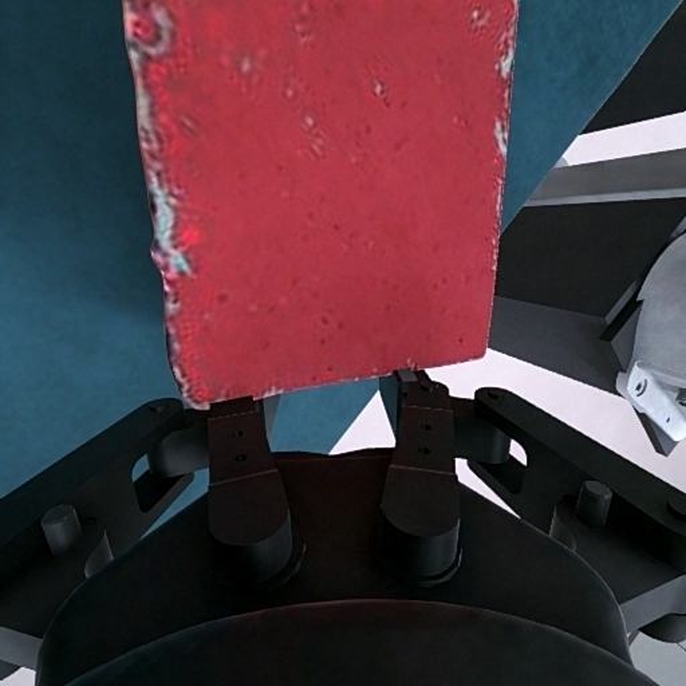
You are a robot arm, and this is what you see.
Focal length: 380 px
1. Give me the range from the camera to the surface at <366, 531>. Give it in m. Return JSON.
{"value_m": 0.066}
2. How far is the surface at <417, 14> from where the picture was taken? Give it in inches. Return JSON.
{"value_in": 4.0}
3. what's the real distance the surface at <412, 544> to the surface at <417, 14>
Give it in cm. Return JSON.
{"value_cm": 12.7}
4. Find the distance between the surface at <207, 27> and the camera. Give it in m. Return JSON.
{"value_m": 0.086}
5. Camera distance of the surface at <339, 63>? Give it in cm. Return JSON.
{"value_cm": 9.8}
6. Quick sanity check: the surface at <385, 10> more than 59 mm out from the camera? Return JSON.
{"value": true}
